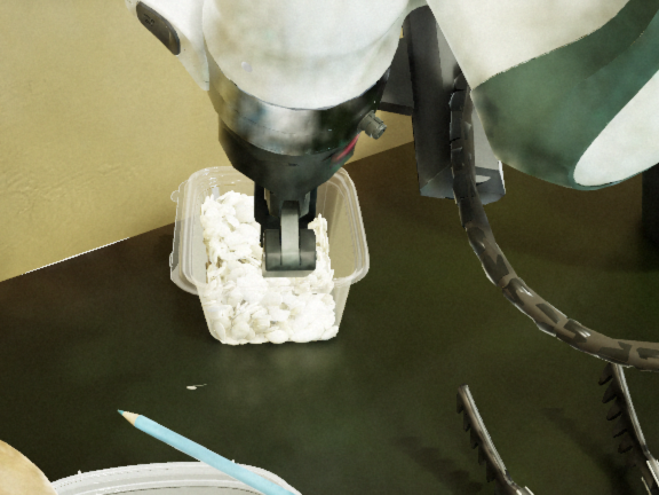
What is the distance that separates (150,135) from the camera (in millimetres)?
894

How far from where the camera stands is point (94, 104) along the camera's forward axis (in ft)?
2.778

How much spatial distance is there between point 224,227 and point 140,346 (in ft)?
0.406

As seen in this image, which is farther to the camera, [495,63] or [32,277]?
[32,277]

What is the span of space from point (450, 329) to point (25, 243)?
346mm

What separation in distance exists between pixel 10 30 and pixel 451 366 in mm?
402

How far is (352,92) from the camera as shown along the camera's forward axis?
0.457 meters

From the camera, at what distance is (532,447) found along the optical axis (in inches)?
27.78

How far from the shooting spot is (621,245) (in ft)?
3.070

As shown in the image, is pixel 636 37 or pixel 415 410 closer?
pixel 636 37

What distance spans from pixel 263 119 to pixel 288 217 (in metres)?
0.107

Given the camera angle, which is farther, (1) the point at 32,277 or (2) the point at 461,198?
(1) the point at 32,277

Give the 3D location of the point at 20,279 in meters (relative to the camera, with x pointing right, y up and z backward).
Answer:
(-0.250, -0.025, -0.864)

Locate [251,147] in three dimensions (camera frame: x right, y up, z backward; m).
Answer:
(-0.038, 0.049, -0.518)

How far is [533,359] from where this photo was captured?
78.9 centimetres

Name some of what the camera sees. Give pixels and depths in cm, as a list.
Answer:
- blue pencil (148, 426): 56.3 cm

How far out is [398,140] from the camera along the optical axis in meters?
1.095

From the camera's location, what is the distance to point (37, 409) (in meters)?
0.725
